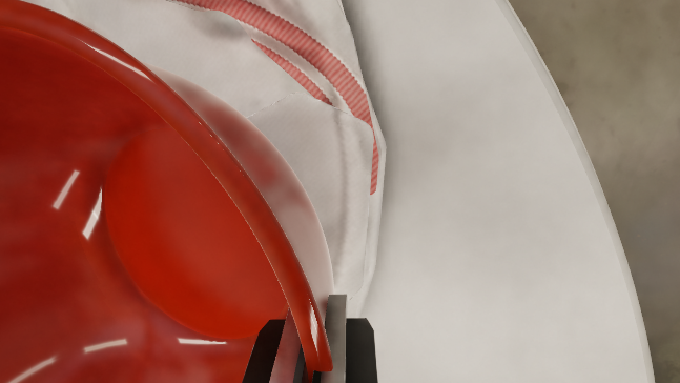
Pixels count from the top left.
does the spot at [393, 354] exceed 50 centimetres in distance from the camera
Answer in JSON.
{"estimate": false}

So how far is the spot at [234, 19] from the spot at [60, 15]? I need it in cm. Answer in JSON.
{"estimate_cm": 9.5}

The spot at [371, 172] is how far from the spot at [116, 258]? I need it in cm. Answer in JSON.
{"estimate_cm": 11.2}

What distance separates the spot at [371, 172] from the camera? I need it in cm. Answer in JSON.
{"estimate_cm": 17.7}

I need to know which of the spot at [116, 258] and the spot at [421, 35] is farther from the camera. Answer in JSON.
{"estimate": "spot at [116, 258]"}

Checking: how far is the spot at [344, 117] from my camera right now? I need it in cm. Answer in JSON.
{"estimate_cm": 17.3}

